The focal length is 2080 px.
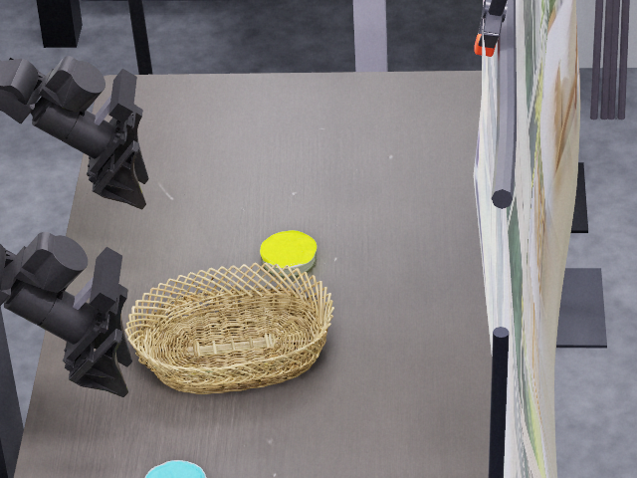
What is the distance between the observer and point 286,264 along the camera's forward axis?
128.88 inches

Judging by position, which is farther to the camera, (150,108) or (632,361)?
(632,361)

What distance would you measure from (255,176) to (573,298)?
1.071m

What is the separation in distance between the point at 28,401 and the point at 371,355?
4.039 feet

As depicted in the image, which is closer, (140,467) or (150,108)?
(140,467)

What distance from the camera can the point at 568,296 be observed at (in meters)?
4.320

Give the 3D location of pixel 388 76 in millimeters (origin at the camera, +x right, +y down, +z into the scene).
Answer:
(124, -288, 3689)

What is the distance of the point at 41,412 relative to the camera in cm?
306.6

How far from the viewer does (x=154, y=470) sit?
2.938 metres

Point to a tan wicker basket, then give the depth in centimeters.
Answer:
[271, 367], 305.0 centimeters

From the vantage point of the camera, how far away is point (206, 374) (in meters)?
3.052

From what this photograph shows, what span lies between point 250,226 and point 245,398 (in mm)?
402

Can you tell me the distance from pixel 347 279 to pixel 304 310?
0.122 metres

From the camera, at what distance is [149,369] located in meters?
3.127

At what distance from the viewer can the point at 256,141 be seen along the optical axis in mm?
3556

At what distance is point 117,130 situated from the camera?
300.7 centimetres

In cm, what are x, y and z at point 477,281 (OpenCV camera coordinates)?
(24.8, 6.6, 325.0)

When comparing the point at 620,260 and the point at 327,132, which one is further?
the point at 620,260
